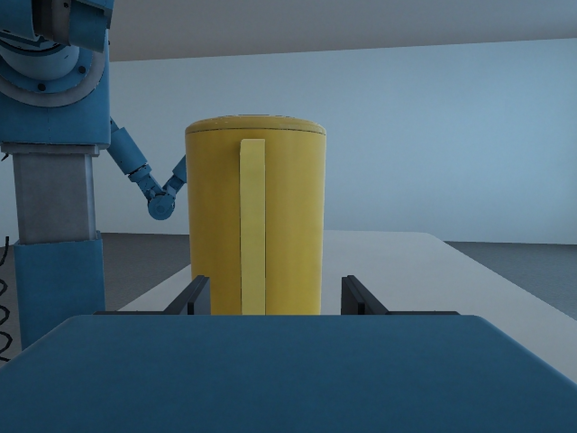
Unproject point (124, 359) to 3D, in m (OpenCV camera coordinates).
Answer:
(-0.040, 0.035, 0.089)

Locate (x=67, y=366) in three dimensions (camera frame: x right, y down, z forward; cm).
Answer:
(-5.2, 3.6, 8.5)

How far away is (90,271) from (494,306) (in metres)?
0.72

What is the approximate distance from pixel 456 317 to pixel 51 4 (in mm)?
405

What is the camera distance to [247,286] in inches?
11.33

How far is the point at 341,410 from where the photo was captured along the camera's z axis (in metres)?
0.07

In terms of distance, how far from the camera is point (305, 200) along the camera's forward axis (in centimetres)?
34.5

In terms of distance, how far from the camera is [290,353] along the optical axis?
9.3cm

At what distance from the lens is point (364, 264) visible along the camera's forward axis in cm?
89.0

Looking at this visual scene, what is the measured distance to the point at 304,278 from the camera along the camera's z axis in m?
0.35

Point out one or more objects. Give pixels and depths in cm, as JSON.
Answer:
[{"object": "yellow jug lid", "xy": [245, 119], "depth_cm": 31.8}]

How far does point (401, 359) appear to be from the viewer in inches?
3.59

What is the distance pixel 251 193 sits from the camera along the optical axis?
0.909 feet

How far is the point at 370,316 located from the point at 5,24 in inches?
16.26

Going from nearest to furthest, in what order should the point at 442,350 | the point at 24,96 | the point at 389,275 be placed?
1. the point at 442,350
2. the point at 24,96
3. the point at 389,275

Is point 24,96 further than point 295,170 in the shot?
Yes

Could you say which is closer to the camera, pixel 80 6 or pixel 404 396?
pixel 404 396

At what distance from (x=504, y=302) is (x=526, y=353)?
62.9cm
